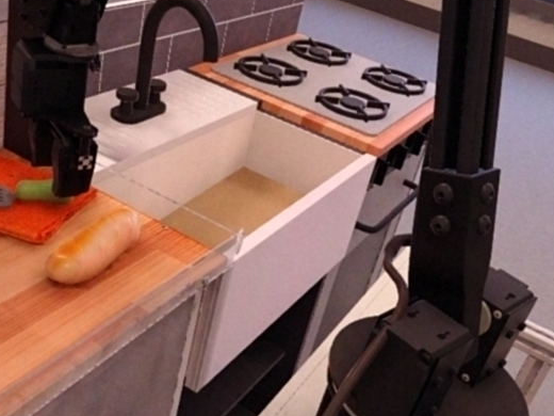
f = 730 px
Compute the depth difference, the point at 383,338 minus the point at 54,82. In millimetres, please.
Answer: Roughly -198 mm
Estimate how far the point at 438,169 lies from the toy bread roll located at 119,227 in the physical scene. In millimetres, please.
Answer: Roughly 303 mm
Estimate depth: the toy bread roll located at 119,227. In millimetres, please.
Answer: Roughly 550 mm
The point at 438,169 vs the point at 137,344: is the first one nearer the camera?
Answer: Yes
